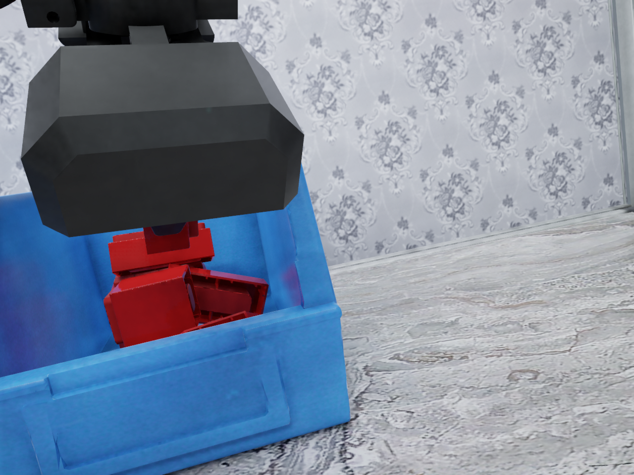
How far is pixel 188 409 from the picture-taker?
0.652 ft

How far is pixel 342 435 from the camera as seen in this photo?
211 millimetres

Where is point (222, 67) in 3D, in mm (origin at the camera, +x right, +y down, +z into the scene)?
(-23, -42, 126)

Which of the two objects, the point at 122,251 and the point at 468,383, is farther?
the point at 122,251

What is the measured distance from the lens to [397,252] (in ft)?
1.719

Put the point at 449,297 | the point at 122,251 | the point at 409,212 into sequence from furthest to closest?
the point at 409,212
the point at 449,297
the point at 122,251

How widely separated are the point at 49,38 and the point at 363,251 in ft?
1.153

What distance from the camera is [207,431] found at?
20.1 cm

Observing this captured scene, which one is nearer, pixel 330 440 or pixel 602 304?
pixel 330 440

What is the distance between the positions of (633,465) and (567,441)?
0.022 metres

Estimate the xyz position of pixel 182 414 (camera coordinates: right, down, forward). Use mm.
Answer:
(-52, 69, 199)

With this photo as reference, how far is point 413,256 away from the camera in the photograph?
50.1cm

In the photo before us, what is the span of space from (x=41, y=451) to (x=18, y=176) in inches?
14.14

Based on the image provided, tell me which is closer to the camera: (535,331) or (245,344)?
(245,344)

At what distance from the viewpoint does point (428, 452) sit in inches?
7.45

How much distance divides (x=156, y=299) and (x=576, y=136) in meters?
0.466

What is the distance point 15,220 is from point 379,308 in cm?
22.5

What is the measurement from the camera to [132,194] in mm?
114

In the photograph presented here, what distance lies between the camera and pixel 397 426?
0.210 meters

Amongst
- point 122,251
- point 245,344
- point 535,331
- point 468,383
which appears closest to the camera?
point 245,344

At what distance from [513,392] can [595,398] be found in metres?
0.031

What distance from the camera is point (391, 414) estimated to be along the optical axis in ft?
0.721

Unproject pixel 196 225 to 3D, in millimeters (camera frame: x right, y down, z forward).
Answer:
(-55, -6, 235)
